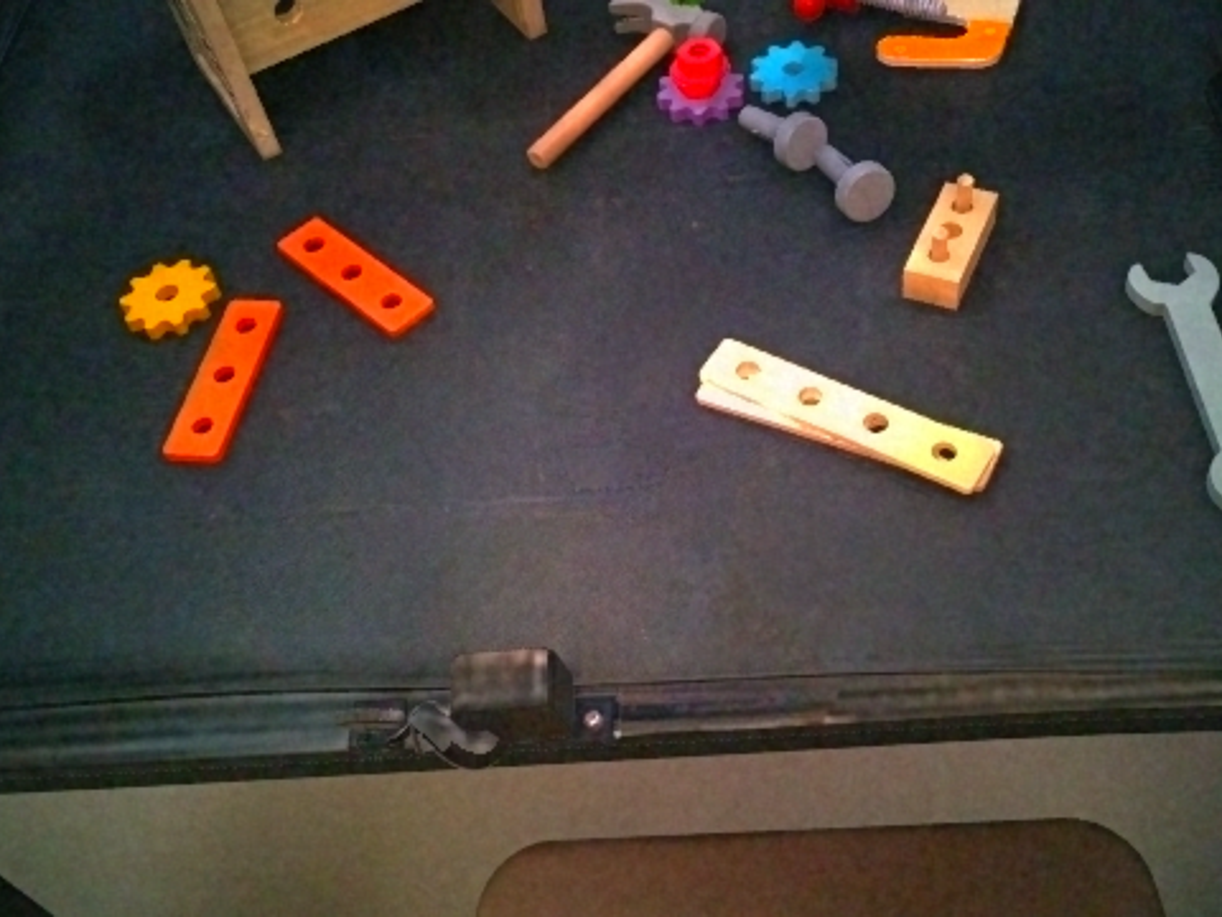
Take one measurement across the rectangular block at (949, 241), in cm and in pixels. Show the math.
Real span: about 3.4 cm
Endpoints: (921, 229), (980, 255)
Span in the image = sqrt((980 - 921)^2 + (255 - 229)^2) = 64 px
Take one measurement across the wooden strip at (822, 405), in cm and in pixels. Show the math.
Real span: about 15.0 cm
Endpoints: (708, 359), (985, 471)
Span in the image = sqrt((985 - 708)^2 + (471 - 359)^2) = 299 px
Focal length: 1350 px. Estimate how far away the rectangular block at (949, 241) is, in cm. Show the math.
Depth = focal length * real span / span in the image = 1350 * 3.4 / 64 = 71.7 cm
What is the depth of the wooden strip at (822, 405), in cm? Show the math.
Depth = focal length * real span / span in the image = 1350 * 15.0 / 299 = 67.7 cm
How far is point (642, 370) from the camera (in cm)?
70.5
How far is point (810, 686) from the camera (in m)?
0.59
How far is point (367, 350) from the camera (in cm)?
73.4
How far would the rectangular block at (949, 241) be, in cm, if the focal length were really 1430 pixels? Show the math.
Depth = focal length * real span / span in the image = 1430 * 3.4 / 64 = 76.0 cm
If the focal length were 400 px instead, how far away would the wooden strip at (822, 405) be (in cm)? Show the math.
Depth = focal length * real span / span in the image = 400 * 15.0 / 299 = 20.1 cm
